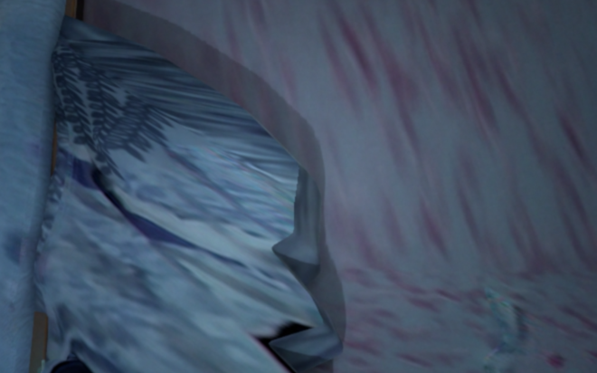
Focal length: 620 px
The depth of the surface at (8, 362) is 550 mm.
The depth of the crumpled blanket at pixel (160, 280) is 609 mm.
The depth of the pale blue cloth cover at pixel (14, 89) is 621 mm.
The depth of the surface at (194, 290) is 617 mm.
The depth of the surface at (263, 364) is 623 mm.
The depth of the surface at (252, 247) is 645 mm.
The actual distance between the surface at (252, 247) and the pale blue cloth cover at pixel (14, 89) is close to 289 mm.
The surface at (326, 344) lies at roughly 687 mm from the camera.
